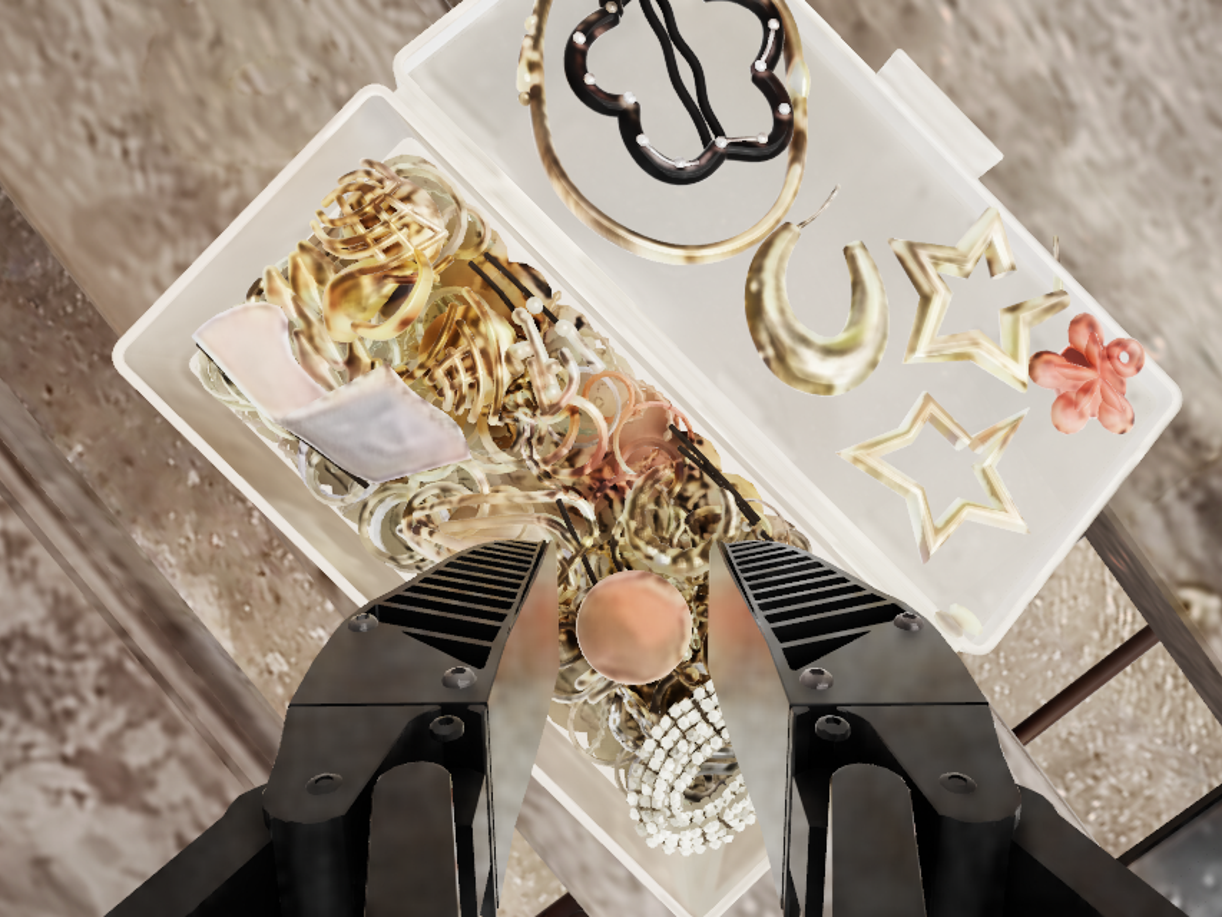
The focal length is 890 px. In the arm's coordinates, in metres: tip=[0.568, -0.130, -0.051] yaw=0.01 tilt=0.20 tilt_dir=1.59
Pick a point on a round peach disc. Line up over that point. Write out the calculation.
Round peach disc: pixel (652, 615)
Going straight down, the gripper lands at: (632, 584)
Gap right in the picture ≈ 0.004 m
Gap up in the picture ≈ -0.006 m
Picture right, in the arm's axes = (cos(yaw), sin(yaw)) = (cos(0.01), sin(0.01)) = (1.000, 0.010)
Picture up, in the arm's axes = (-sin(yaw), cos(yaw)) = (-0.010, 1.000)
Move = gap right · picture right + gap up · picture up = 0.004 · (1.000, 0.010) + (-0.006) · (-0.010, 1.000) = (0.004, -0.006) m
Target = tip + move = (0.568, -0.130) + (0.004, -0.006) = (0.572, -0.136) m
Length of the move = √(0.004² + (-0.006)²) = 0.007 m
Lined up before the move (within 0.02 m)? 0.007 < 0.02, so yes
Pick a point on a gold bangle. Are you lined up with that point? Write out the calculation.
Gold bangle: pixel (671, 252)
Going straight down, the gripper lands at: (632, 584)
Gap right in the picture ≈ 0.007 m
Gap up in the picture ≈ 0.063 m
Picture right, in the arm's axes = (cos(yaw), sin(yaw)) = (cos(0.01), sin(0.01)) = (1.000, 0.010)
Picture up, in the arm's axes = (-sin(yaw), cos(yaw)) = (-0.010, 1.000)
Move = gap right · picture right + gap up · picture up = 0.007 · (1.000, 0.010) + 0.063 · (-0.010, 1.000) = (0.006, 0.063) m
Target = tip + move = (0.568, -0.130) + (0.006, 0.063) = (0.574, -0.067) m
Length of the move = √(0.006² + 0.063²) = 0.063 m
Lined up (within 0.02 m)? 0.063 ≥ 0.02, so no
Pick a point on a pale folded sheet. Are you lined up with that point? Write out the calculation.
Pale folded sheet: pixel (396, 443)
Going straight down, the gripper lands at: (632, 584)
Gap right in the picture ≈ -0.045 m
Gap up in the picture ≈ 0.027 m
Picture right, in the arm's axes = (cos(yaw), sin(yaw)) = (cos(0.01), sin(0.01)) = (1.000, 0.010)
Picture up, in the arm's axes = (-sin(yaw), cos(yaw)) = (-0.010, 1.000)
Move = gap right · picture right + gap up · picture up = -0.045 · (1.000, 0.010) + 0.027 · (-0.010, 1.000) = (-0.045, 0.027) m
Target = tip + move = (0.568, -0.130) + (-0.045, 0.027) = (0.523, -0.103) m
Length of the move = √((-0.045)² + 0.027²) = 0.052 m
Lined up (within 0.02 m)? 0.052 ≥ 0.02, so no
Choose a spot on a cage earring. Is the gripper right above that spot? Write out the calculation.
Cage earring: pixel (371, 229)
Going straight down, the gripper lands at: (632, 584)
Gap right in the picture ≈ -0.048 m
Gap up in the picture ≈ 0.067 m
Picture right, in the arm's axes = (cos(yaw), sin(yaw)) = (cos(0.01), sin(0.01)) = (1.000, 0.010)
Picture up, in the arm's axes = (-sin(yaw), cos(yaw)) = (-0.010, 1.000)
Move = gap right · picture right + gap up · picture up = -0.048 · (1.000, 0.010) + 0.067 · (-0.010, 1.000) = (-0.049, 0.067) m
Target = tip + move = (0.568, -0.130) + (-0.049, 0.067) = (0.519, -0.063) m
Length of the move = √((-0.049)² + 0.067²) = 0.083 m
Lined up (within 0.02 m)? 0.083 ≥ 0.02, so no
